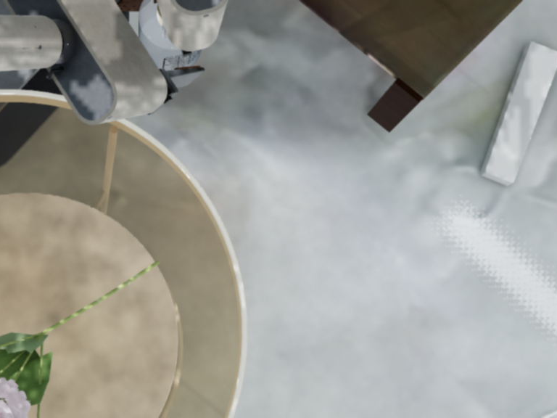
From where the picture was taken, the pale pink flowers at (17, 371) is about one hundred two centimetres away.
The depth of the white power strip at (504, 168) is one hundred sixty-nine centimetres.
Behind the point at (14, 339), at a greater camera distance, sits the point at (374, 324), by fifty-nine centimetres.
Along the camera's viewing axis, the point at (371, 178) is one hundred sixty-seven centimetres out.
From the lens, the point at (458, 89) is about one hundred seventy-four centimetres away.
